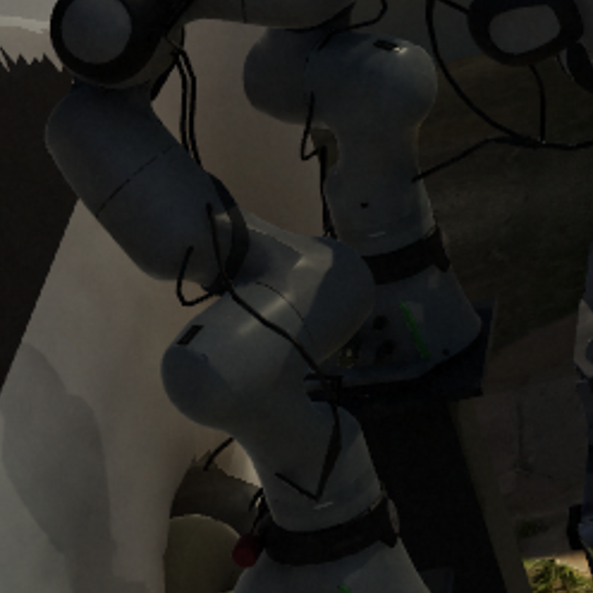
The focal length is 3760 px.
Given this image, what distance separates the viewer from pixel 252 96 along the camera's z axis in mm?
4225

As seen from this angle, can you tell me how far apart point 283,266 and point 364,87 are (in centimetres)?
51.8

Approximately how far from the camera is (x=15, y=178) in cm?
441.6

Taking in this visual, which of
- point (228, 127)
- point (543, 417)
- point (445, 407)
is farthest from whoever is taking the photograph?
point (543, 417)

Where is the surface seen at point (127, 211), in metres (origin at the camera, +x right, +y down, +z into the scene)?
(-0.161, -0.081, 3.602)

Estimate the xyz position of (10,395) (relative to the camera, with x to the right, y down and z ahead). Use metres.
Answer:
(-0.315, 0.109, 4.143)

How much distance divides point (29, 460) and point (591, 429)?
0.707 meters

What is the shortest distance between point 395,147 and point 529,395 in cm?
190.5

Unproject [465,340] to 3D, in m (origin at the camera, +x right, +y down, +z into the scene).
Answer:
(0.191, 0.050, 4.264)

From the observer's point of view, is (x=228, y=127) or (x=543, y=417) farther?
(x=543, y=417)

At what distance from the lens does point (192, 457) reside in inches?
183.05

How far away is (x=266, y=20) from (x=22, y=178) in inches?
35.07

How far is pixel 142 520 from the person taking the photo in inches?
173.26

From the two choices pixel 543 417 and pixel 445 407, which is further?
pixel 543 417

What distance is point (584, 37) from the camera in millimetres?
3544

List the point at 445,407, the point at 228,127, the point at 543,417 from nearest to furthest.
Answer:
the point at 445,407 → the point at 228,127 → the point at 543,417

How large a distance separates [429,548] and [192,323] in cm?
85.0

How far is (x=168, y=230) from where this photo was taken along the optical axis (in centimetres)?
359.3

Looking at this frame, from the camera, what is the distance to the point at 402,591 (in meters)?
3.708

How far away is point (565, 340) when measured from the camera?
241.69 inches

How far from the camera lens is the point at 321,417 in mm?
3622

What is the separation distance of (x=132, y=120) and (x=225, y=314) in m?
0.213
